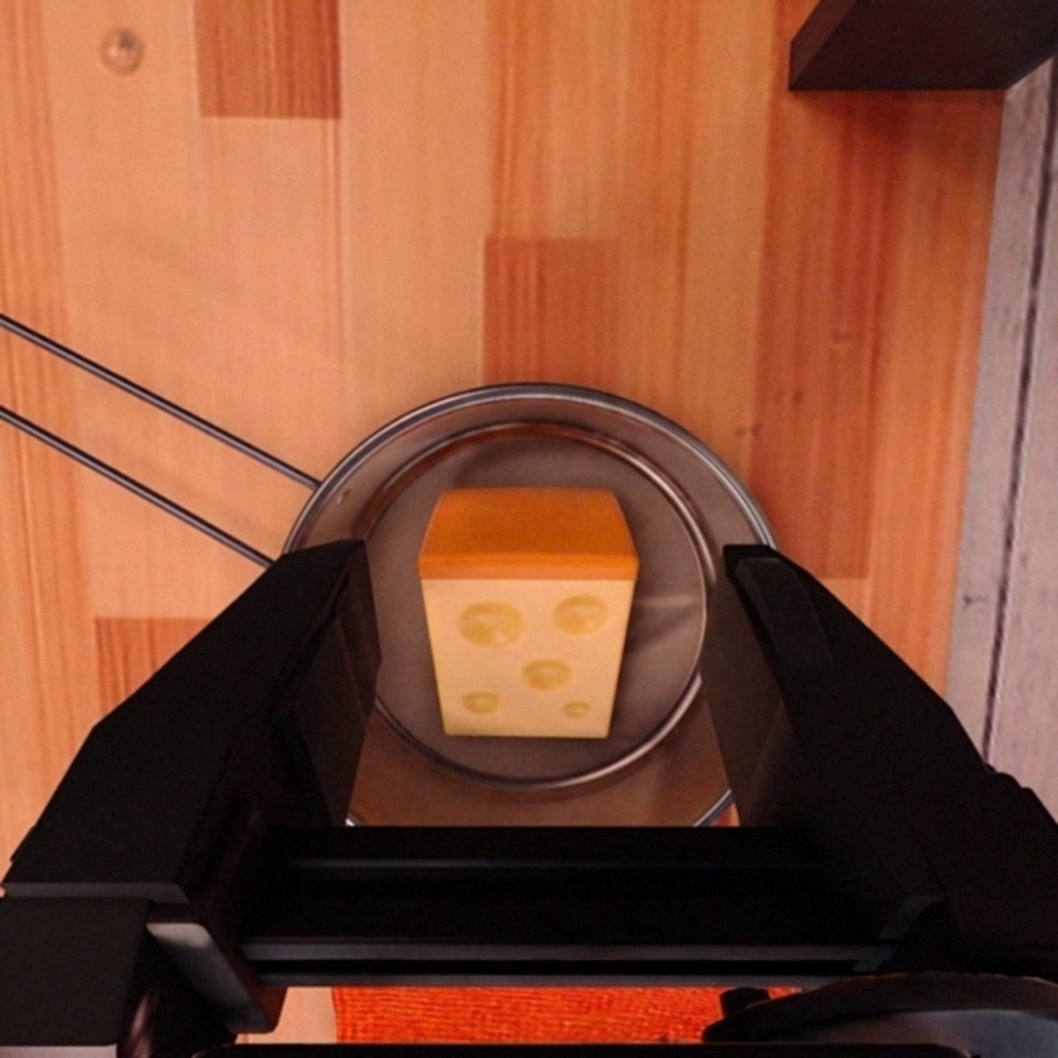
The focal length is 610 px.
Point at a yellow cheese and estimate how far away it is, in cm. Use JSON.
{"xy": [524, 613], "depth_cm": 11.2}
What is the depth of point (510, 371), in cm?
13.6
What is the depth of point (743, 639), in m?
0.07
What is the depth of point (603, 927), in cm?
5.1
